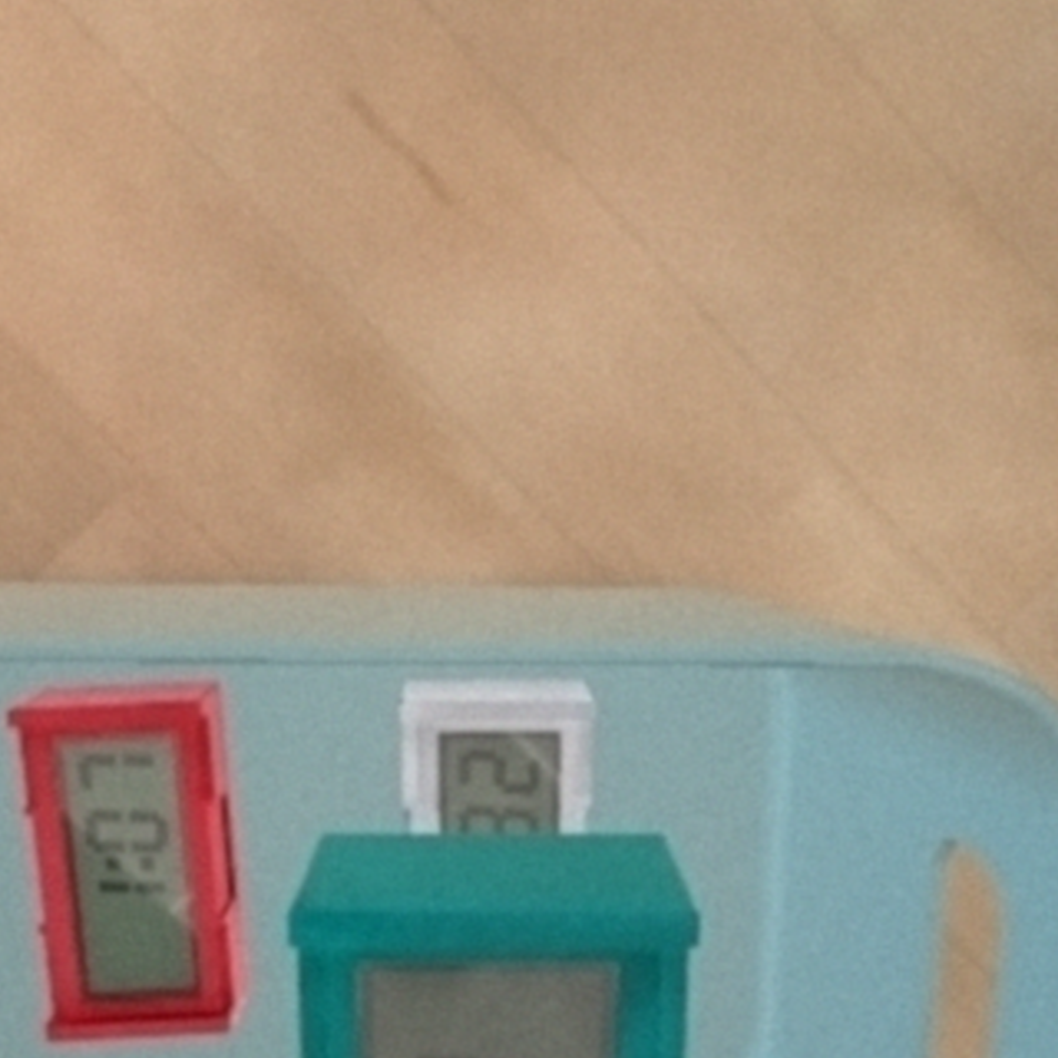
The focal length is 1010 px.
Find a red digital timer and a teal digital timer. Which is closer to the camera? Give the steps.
Red digital timer: pixel (127, 778), depth ~ 17.9 cm
Teal digital timer: pixel (524, 1033), depth ~ 8.6 cm
Compare the depths: 8.6 < 17.9
Closer: teal digital timer
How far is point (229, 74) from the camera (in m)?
0.178
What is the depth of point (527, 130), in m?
0.181
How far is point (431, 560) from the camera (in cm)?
19.2
